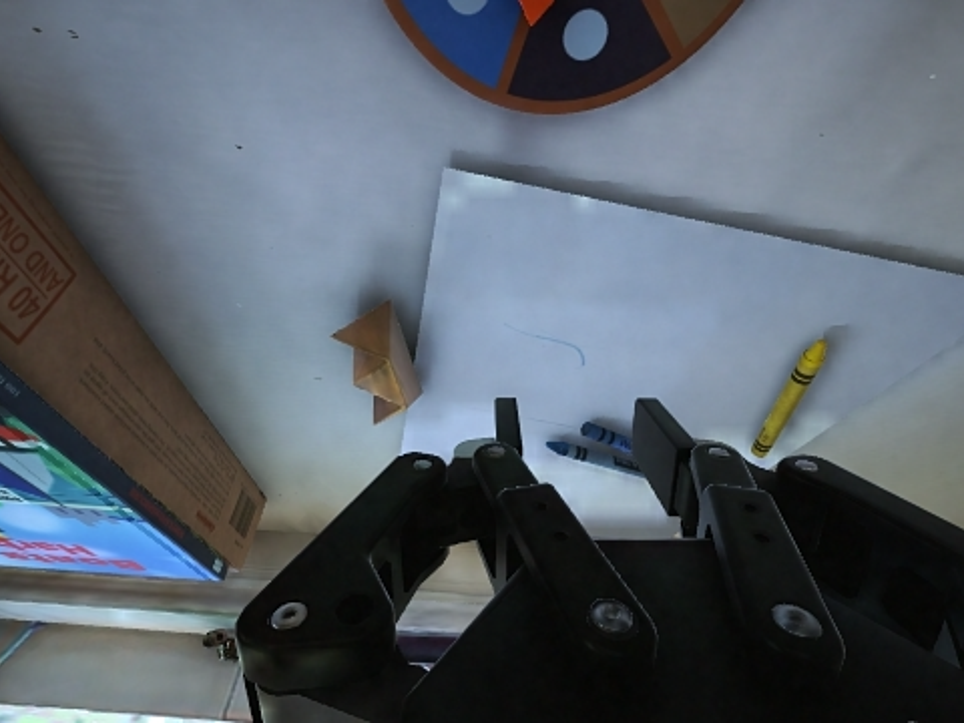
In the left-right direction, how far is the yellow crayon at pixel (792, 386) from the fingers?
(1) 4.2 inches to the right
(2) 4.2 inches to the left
(1) 4.2 inches to the right
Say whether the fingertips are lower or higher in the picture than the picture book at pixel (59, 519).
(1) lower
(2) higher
(2) higher
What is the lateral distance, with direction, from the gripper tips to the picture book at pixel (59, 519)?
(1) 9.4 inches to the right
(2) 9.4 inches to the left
(2) 9.4 inches to the left
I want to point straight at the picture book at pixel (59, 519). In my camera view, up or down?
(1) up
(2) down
(2) down
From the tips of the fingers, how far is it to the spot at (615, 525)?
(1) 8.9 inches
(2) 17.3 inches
(1) 8.9 inches
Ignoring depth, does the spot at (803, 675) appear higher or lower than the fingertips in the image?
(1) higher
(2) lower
(2) lower
